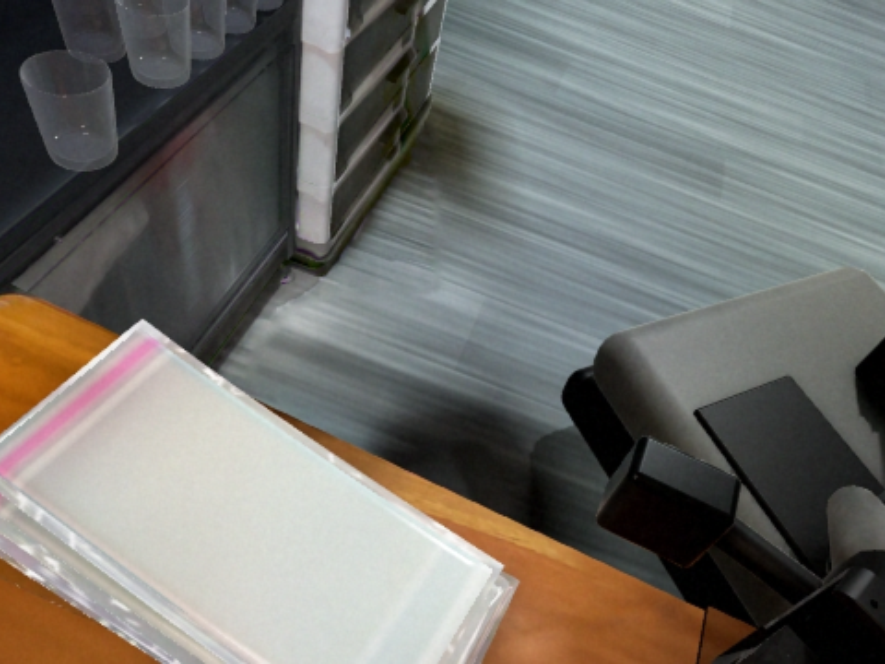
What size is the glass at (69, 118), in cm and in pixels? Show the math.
Actual span ≈ 7.8 cm
Endpoints: (63, 49), (75, 171)
Span in the image = √((75 - 63)² + (171 - 49)²) = 123 px
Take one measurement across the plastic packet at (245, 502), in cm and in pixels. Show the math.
Actual span ≈ 9.2 cm
Endpoints: (166, 619), (296, 428)
Span in the image = √((296 - 166)² + (619 - 428)²) = 231 px
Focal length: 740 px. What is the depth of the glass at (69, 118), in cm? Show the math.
Depth = focal length · actual span / span in the image = 740 · 7.8 / 123 = 46.9 cm
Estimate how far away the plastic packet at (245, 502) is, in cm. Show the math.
Depth = focal length · actual span / span in the image = 740 · 9.2 / 231 = 29.5 cm
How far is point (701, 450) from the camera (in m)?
0.763
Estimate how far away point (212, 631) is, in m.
0.276
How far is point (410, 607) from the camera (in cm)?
29.6
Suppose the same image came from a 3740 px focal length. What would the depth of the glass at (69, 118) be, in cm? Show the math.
Depth = focal length · actual span / span in the image = 3740 · 7.8 / 123 = 237.2 cm
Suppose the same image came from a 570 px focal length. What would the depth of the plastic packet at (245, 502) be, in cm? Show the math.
Depth = focal length · actual span / span in the image = 570 · 9.2 / 231 = 22.7 cm
